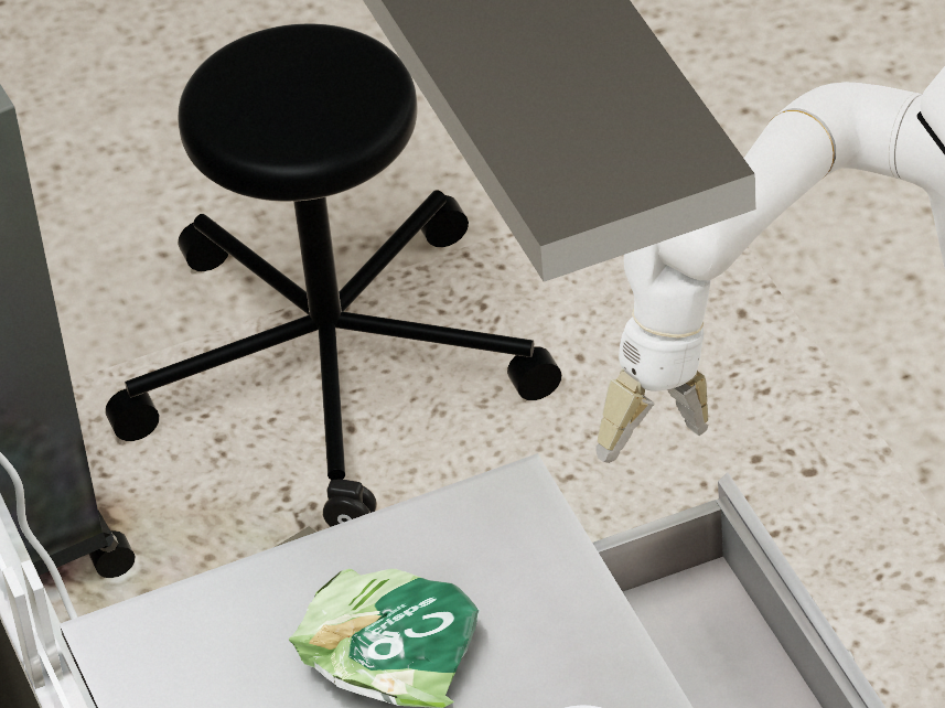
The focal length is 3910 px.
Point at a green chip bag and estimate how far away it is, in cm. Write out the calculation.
Position in the image: (380, 621)
Edge pixels: (306, 609), (463, 655)
Apparent span = √((463 − 306)² + (655 − 609)²) = 164 px
Real span ≈ 18.6 cm
Depth = focal length × real span / apparent span = 3910 × 18.6 / 164 = 443.5 cm
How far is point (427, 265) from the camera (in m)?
6.054
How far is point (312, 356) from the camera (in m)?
5.931
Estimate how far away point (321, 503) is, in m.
5.716
